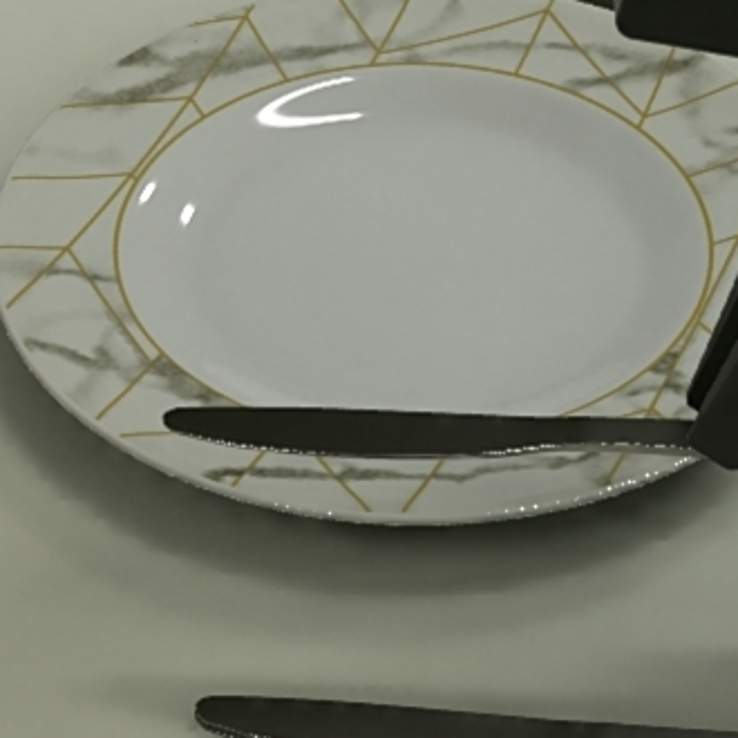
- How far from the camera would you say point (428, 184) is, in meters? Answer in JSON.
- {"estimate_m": 0.790}
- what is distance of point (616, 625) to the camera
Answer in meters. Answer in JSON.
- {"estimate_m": 0.660}
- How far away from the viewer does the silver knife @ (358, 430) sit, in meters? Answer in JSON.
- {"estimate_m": 0.608}
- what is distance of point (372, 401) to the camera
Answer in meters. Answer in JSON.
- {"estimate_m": 0.715}
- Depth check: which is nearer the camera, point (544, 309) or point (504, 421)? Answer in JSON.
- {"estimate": "point (504, 421)"}
